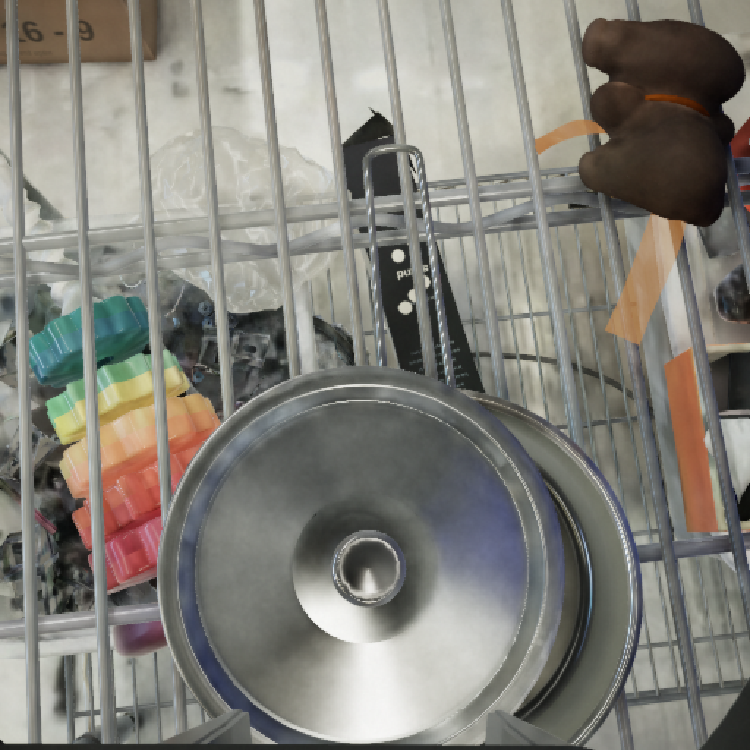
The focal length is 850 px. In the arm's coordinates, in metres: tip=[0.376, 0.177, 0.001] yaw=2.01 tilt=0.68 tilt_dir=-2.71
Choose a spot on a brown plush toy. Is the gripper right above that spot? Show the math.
Brown plush toy: at (658, 132)
Spot straight below the gripper: (370, 684)
Offset right in the image ≈ 0.083 m
Offset up in the image ≈ 0.148 m
Image right, in the arm's axes = (cos(yaw), sin(yaw)) = (cos(2.01), sin(2.01)) = (-0.425, 0.905)
Image up, in the arm's axes = (-sin(yaw), cos(yaw)) = (-0.905, -0.425)
Move = offset right × image right + offset up × image up = 0.083 × (-0.425, 0.905) + 0.148 × (-0.905, -0.425) = (-0.169, 0.012) m
Goal = tip + move = (0.376, 0.177) + (-0.169, 0.012) = (0.207, 0.189) m
Distance to move = √((-0.169)² + 0.012²) = 0.169 m
Lined up (within 0.02 m)? 0.169 ≥ 0.02, so no
